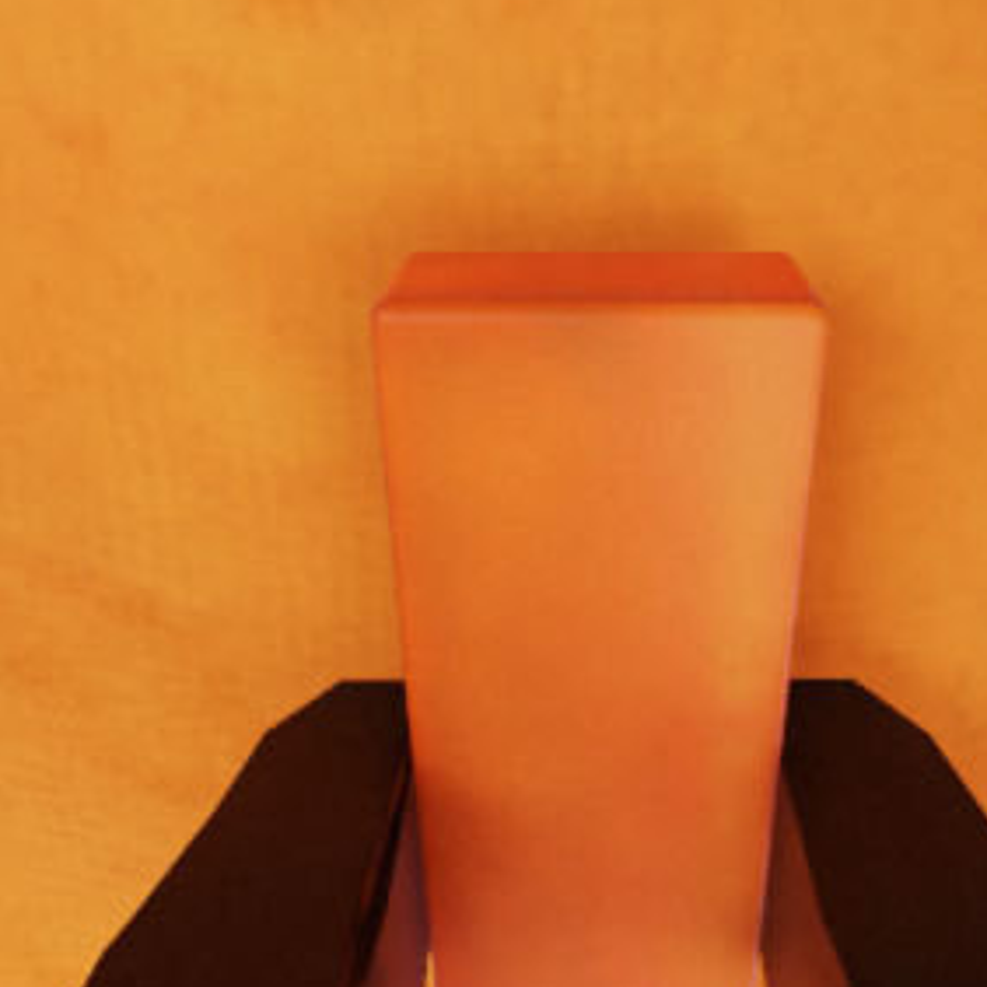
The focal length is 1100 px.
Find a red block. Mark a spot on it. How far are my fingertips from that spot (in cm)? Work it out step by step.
Where the fingertips would meet: pixel (594, 781), depth ≈ 10.1 cm
Red block: pixel (631, 379), depth ≈ 7.1 cm
Ahead = object depth − fingertip depth = 7.1 − 10.1 = -3.0 cm
Right of the fingertips ≈ 0.2 cm
Down from the fingertips ≈ -3.2 cm
Straight-line distance = √(ahead² + right² + down²) = √((-3.0)² + 0.2² + (-3.2)²) = 4.4 cm
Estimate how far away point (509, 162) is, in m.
0.09
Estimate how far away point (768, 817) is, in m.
0.09
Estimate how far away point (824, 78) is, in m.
0.08
